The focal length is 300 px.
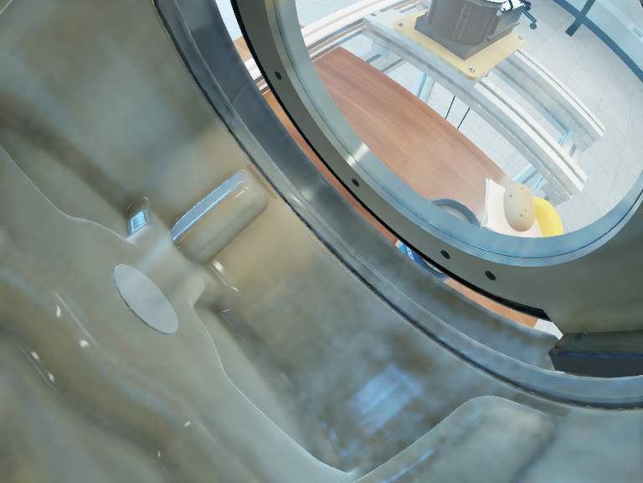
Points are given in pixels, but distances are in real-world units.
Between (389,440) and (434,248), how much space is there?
0.109 m

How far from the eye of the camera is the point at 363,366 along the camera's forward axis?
0.154m

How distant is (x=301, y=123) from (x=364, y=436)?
188 millimetres

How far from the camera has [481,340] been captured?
14.1 cm

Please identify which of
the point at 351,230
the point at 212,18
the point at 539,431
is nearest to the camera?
the point at 539,431

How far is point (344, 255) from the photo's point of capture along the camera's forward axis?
19.8cm

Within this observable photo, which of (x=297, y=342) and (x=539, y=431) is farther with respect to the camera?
(x=297, y=342)

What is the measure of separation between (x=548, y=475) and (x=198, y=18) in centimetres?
24.9

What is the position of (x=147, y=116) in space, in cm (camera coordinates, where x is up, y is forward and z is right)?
(7.3, 14.1, -10.2)

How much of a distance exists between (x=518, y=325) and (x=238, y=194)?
0.590 feet

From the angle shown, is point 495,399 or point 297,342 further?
point 297,342

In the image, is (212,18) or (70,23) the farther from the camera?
(212,18)

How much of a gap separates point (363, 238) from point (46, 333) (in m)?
0.199

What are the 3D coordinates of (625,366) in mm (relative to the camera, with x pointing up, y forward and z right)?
(-43, 56, 105)

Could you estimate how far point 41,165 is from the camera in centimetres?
8.7

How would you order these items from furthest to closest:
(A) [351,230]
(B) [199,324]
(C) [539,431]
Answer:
1. (A) [351,230]
2. (B) [199,324]
3. (C) [539,431]

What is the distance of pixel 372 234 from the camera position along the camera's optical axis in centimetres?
21.9

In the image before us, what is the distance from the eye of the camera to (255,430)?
74 mm

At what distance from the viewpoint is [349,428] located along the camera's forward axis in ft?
0.420

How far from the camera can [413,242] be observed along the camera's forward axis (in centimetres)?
18.5

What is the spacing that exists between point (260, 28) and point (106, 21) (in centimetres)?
8.0

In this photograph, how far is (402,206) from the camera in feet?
0.562

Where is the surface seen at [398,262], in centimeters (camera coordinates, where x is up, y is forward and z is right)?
(-1.5, 20.6, 5.5)
